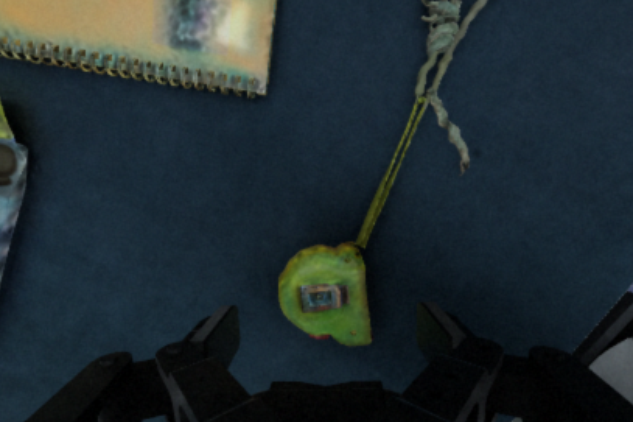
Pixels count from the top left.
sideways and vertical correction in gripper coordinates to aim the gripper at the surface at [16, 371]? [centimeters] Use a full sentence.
Move the gripper 28.4 cm to the left and 10.2 cm down.
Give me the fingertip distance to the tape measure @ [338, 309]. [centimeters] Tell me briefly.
Around 7.2 cm to the tape measure @ [338, 309].
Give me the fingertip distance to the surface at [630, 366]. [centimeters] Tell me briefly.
Around 25.8 cm to the surface at [630, 366].
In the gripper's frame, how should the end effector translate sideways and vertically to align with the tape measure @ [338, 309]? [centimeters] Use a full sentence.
It's 0.8 cm to the right and 2.4 cm down in the gripper's frame.
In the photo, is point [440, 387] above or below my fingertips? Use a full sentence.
In the photo, point [440, 387] is below the fingertips.
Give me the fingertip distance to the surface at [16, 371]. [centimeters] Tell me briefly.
Around 31.8 cm to the surface at [16, 371].
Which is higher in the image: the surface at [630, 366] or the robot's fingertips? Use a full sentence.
The robot's fingertips are higher in the image.
